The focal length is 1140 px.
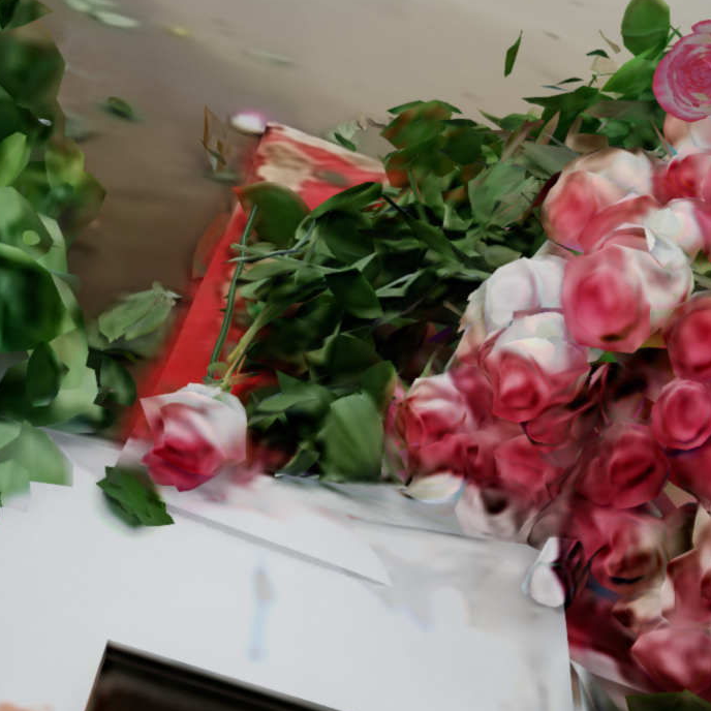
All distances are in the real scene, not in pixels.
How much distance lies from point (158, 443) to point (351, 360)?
136 mm

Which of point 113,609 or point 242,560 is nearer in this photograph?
point 113,609

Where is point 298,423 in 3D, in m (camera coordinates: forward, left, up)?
(0.585, 0.029, -0.035)

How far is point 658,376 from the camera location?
1.702 ft

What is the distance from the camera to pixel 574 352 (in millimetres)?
500

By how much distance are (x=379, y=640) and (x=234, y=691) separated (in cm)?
12.8

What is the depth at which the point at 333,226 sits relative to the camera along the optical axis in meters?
0.683

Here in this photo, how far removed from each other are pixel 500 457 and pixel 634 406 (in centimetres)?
6.7

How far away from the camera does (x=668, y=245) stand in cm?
47.6

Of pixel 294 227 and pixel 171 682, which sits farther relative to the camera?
pixel 294 227

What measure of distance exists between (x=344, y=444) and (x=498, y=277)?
0.365 ft

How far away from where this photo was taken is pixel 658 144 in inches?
26.85

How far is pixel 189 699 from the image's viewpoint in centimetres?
36.2

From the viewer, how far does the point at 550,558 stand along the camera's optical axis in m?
0.495

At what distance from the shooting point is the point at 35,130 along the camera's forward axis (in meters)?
0.637

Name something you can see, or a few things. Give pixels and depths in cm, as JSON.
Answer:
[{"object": "single rose", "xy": [182, 427], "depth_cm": 51.4}]

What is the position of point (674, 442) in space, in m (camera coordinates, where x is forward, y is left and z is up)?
(0.486, -0.135, -0.037)
